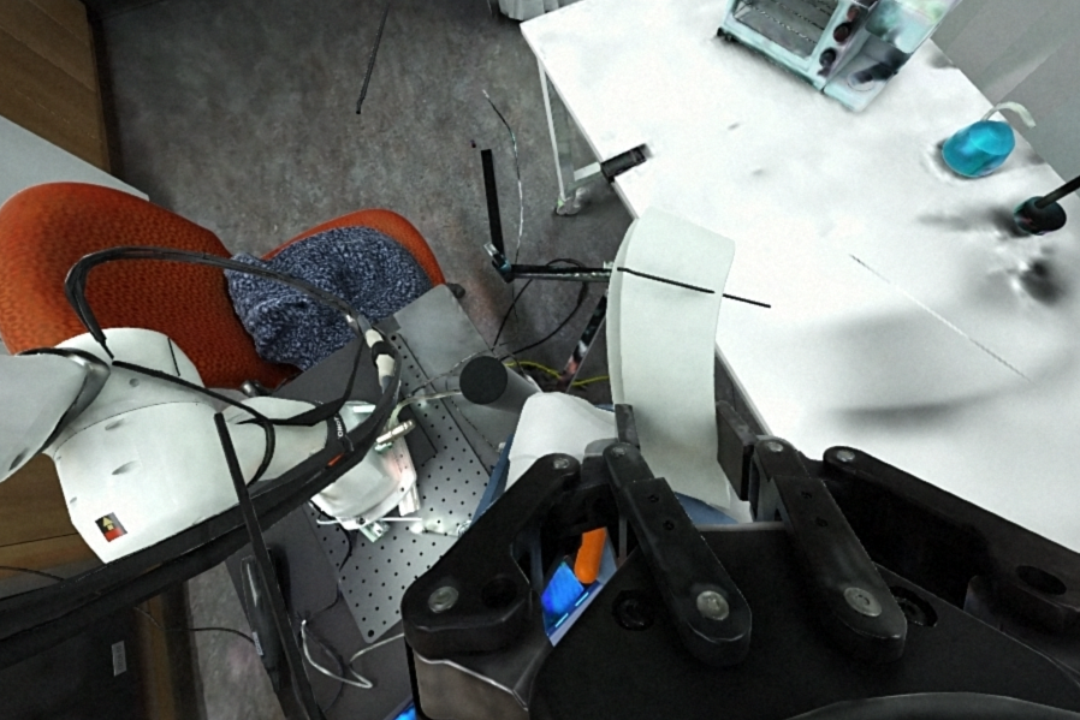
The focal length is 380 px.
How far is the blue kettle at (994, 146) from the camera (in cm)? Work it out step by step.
Actual size ≈ 10.2 cm
Opposite edges: (976, 122), (1005, 161)
Size in the image = √((1005 - 976)² + (161 - 122)²) = 49 px
Distance from the camera = focal length × actual size / size in the image = 380 × 10.2 / 49 = 79.1 cm
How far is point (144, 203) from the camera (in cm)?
84.9
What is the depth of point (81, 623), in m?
0.075
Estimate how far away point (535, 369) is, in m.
1.537
